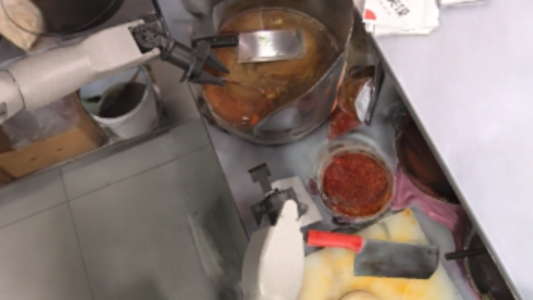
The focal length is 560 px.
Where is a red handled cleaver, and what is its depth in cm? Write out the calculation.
Location: (397, 252)
Opposite edges: (368, 276), (373, 239)
Size in pixels = √((373 - 368)² + (276 - 239)²) = 37 px
Real size ≈ 8.2 cm
Distance from the camera = focal length · real size / size in pixels = 560 · 8.2 / 37 = 124.1 cm
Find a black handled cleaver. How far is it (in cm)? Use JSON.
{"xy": [276, 45], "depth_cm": 145.9}
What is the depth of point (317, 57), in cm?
144.2
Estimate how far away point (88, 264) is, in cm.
209.8
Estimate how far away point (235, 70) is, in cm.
143.9
